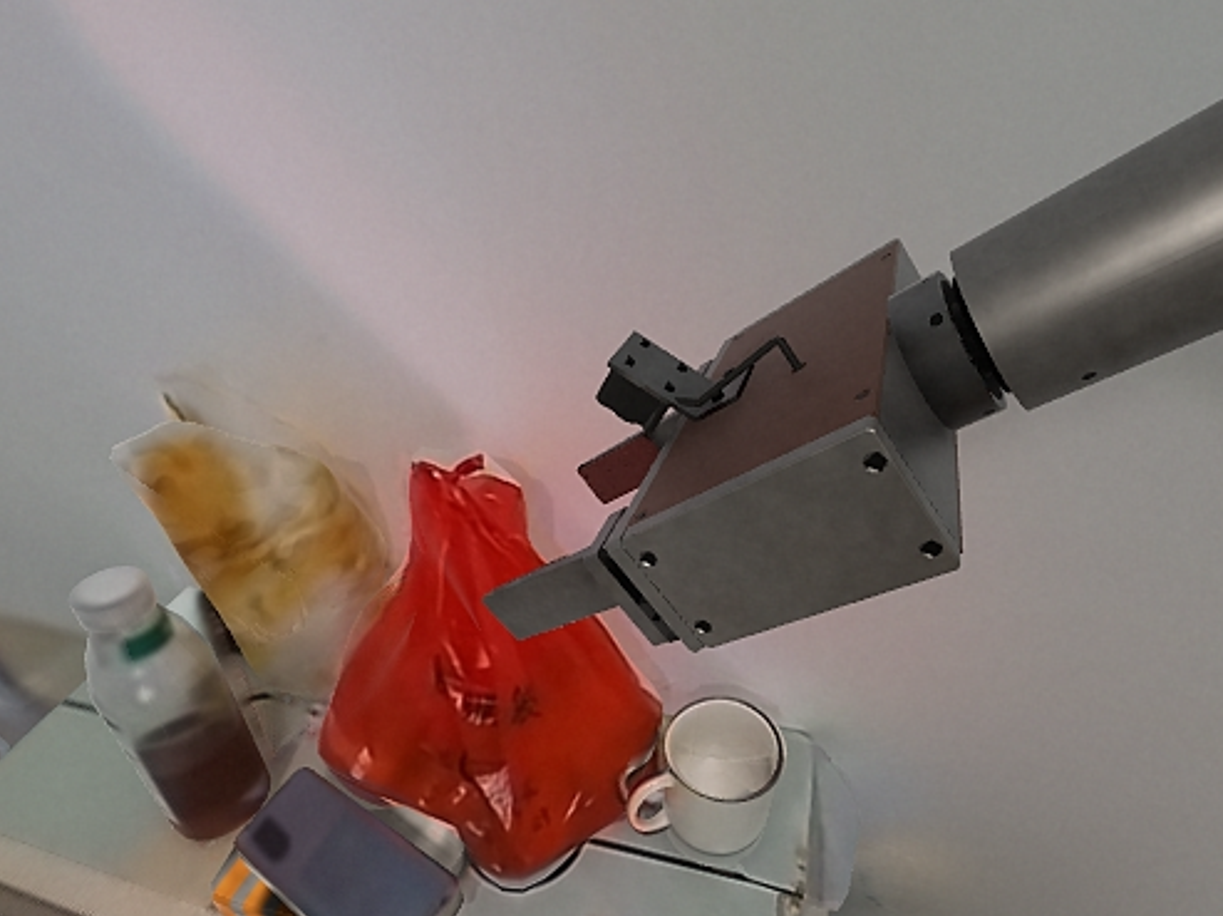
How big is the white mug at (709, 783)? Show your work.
True size: about 13.0 cm
Edges: (677, 850), (750, 702)
Size in pixels = sqrt((750 - 677)^2 + (850 - 702)^2) = 165 px
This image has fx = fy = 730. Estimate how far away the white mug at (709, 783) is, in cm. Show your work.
Depth = focal length * true size / size in pixels = 730 * 13.0 / 165 = 57.5 cm
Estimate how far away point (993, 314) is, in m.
0.189
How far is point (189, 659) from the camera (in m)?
0.496
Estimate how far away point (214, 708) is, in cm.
52.2
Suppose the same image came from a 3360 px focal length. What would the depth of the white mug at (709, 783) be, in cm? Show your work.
Depth = focal length * true size / size in pixels = 3360 * 13.0 / 165 = 264.7 cm
